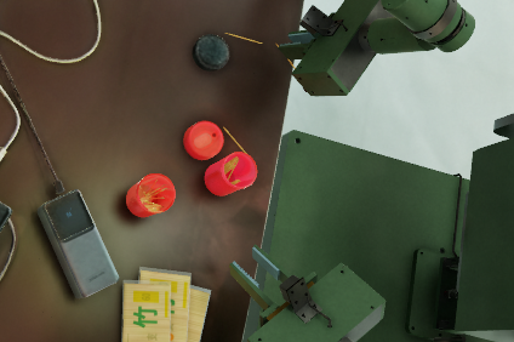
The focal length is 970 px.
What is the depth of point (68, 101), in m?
1.300
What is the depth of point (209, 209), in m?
1.313
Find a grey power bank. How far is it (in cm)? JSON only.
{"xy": [83, 257], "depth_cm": 120.0}
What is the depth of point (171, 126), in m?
1.329
